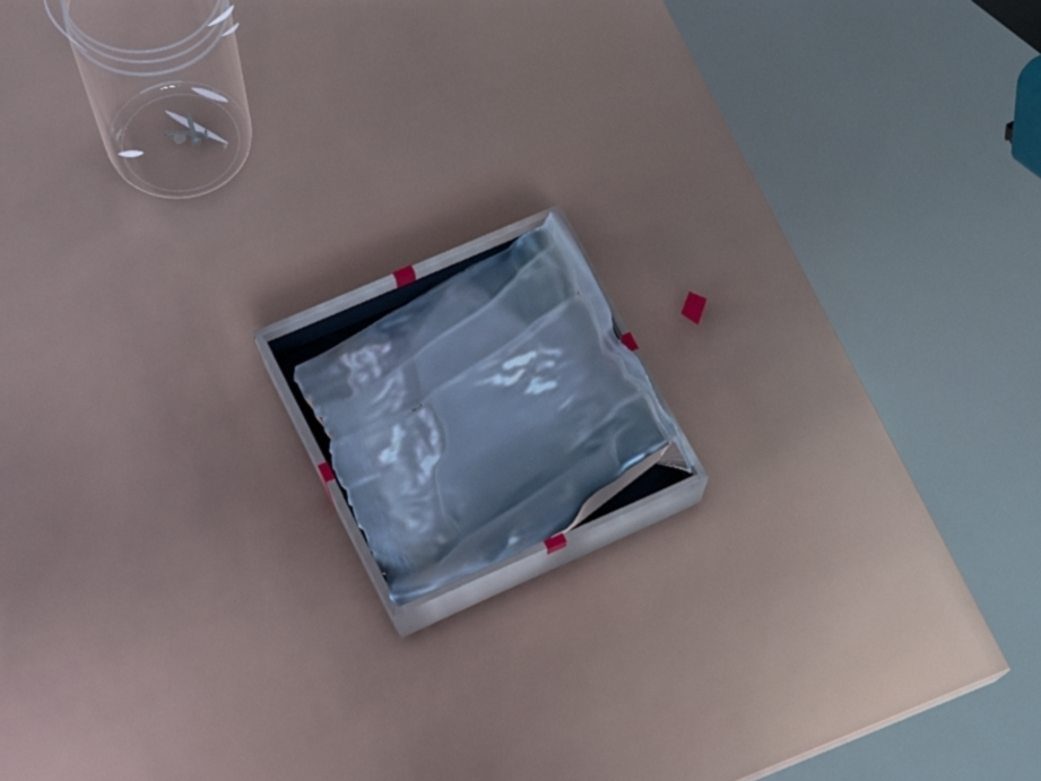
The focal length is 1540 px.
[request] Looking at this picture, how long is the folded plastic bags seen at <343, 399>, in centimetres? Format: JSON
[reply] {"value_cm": 17}
